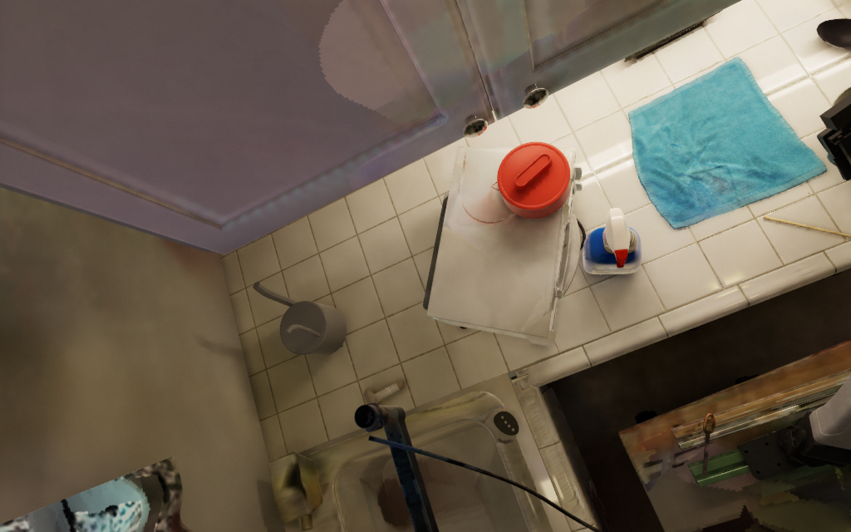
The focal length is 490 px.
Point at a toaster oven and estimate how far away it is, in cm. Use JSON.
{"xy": [477, 243], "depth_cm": 89.7}
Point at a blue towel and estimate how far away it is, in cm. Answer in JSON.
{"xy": [706, 122], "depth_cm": 100.6}
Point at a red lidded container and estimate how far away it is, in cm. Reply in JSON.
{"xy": [519, 182], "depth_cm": 82.3}
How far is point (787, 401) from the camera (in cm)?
96.1
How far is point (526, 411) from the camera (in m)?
1.002
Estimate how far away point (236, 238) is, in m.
0.671
